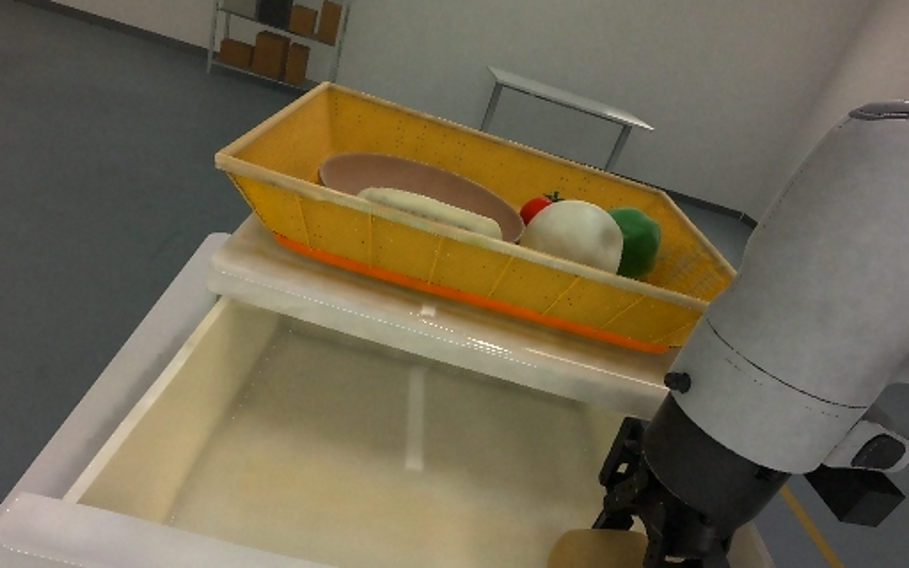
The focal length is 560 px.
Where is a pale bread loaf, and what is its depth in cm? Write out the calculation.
Pixel: (426, 210)
Edges: (365, 189), (500, 229)
Size in the image = sqrt((500 - 365)**2 + (229 - 189)**2) = 141 px
True size ~ 9.7 cm
Depth = focal length * true size / size in the image = 560 * 9.7 / 141 = 38.5 cm
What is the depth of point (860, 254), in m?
0.235
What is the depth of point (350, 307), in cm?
39.6
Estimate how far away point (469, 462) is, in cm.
50.8
